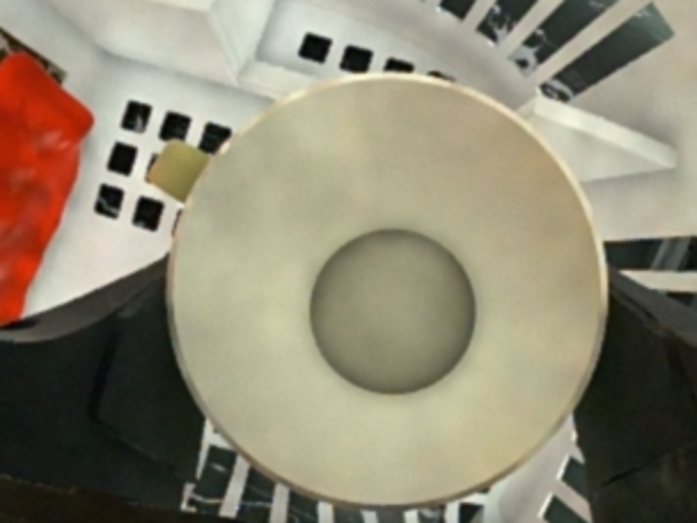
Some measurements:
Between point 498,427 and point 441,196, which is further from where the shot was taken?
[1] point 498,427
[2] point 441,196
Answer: 2
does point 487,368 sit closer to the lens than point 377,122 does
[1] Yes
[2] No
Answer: 2
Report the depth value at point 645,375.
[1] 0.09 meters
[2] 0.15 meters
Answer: 1
